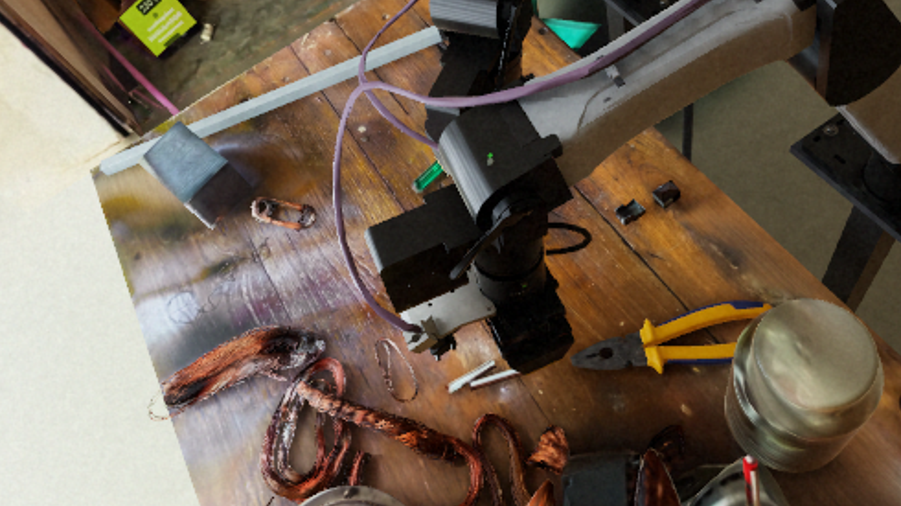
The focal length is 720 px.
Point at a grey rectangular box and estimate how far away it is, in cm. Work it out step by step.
Pixel: (206, 184)
Opposite edges: (158, 139), (233, 207)
Size in the image = √((233 - 158)² + (207 - 139)²) = 101 px
Real size ≈ 14.7 cm
Distance = focal length × real size / size in the image = 720 × 14.7 / 101 = 104.8 cm
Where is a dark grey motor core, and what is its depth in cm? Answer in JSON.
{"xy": [620, 501], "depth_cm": 64.7}
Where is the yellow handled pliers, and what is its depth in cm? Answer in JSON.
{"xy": [644, 352], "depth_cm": 75.1}
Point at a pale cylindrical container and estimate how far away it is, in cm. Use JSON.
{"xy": [786, 374], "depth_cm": 53.9}
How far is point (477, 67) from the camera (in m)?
0.651
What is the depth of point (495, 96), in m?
0.466
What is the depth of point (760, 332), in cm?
56.0
